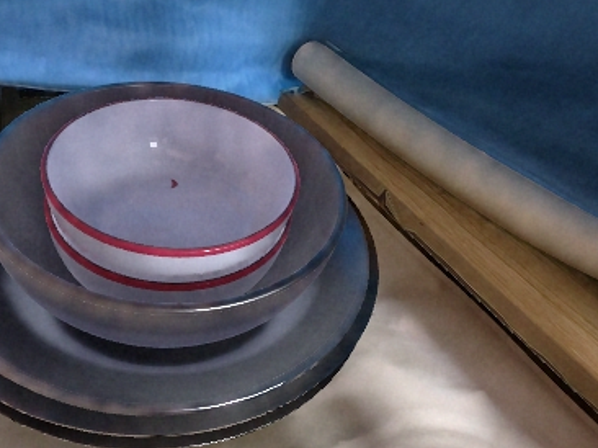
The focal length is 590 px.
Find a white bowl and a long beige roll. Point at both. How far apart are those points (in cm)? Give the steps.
White bowl: pixel (219, 187), depth ≈ 24.4 cm
Long beige roll: pixel (459, 170), depth ≈ 24.1 cm
Gap across the image ≈ 9.9 cm
Depth gap = 24.4 - 24.1 = 0.3 cm
Distance = sqrt(gap across the image^2 + depth gap^2) = sqrt(9.9^2 + 0.3^2) = 9.9 cm
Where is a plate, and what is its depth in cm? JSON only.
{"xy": [182, 422], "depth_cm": 17.0}
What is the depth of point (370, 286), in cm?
22.8
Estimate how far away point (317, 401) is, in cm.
23.1
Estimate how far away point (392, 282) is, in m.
0.291
